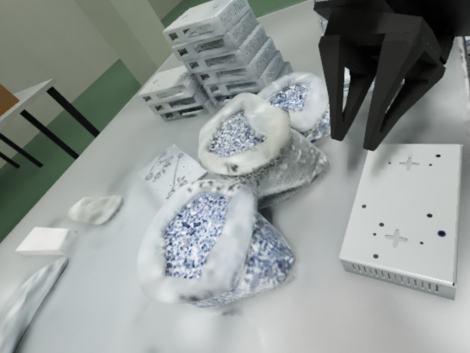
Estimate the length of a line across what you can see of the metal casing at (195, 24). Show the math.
Physical span ≈ 15.6 cm
Endpoints: (164, 36), (249, 6)
Apparent span = √((249 - 164)² + (36 - 6)²) = 90 px
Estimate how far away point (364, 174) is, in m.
0.282
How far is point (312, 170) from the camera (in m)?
0.326
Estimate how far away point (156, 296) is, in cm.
25.2
